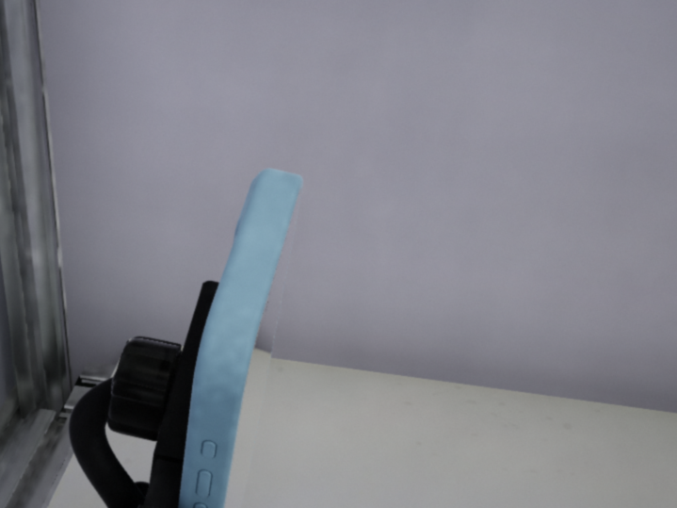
Need depth of the spot at (438, 483) from the camera. I need it in centimeters. Number only.

58

Given the spot at (649, 139) and the light blue phone located at (206, 496), return the one farther from the camera.

spot at (649, 139)

Between the spot at (23, 87) and the spot at (239, 493), which is at greater depth?

spot at (23, 87)

i need the depth for the spot at (22, 219)
I need it in centimeters. Number only.

61

Range to the spot at (170, 459) (centimeters)? Number only.

28

Distance between the spot at (438, 483) and the light blue phone located at (206, 496) please
I need it in centimeters. Number only.

33

The spot at (170, 459) and the spot at (23, 87): distance (centimeters)? Number only.

34

